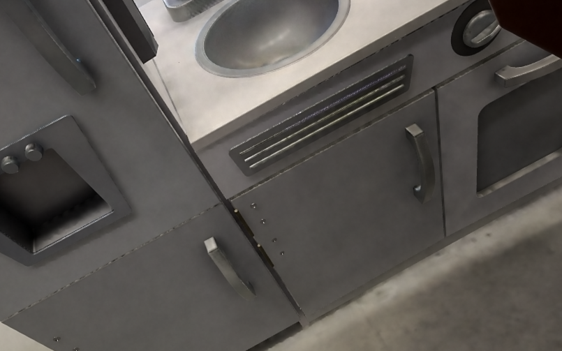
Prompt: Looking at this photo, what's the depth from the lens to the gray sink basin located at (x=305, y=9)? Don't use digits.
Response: twenty-one inches

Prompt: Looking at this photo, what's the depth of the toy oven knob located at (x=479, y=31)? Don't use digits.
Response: eighteen inches

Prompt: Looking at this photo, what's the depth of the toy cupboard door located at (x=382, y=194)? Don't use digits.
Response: twenty-two inches

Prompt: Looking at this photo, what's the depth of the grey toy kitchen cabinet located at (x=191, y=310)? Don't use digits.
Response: twenty-two inches

